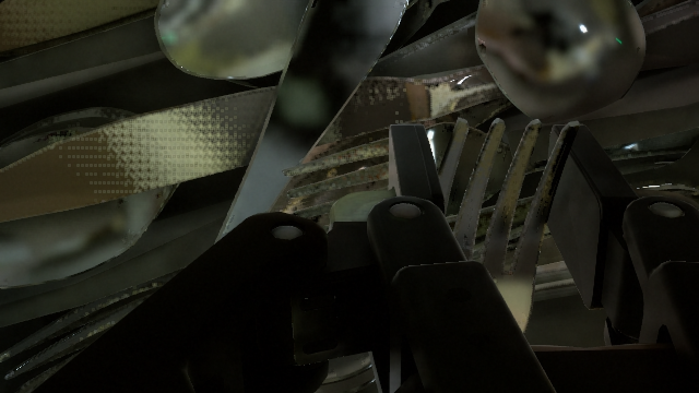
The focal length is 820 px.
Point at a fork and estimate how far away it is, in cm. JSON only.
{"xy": [498, 230], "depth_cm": 17.4}
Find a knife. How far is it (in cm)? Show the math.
Position in the image: (142, 168)
Endpoints: (129, 116), (147, 190)
Size in the image = √((147 − 129)² + (190 − 116)²) = 76 px
True size ≈ 2.2 cm
Depth = focal length × true size / size in the image = 820 × 2.2 / 76 = 23.7 cm
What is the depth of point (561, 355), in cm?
9.9
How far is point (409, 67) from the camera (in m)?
0.232
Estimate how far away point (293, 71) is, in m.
0.215
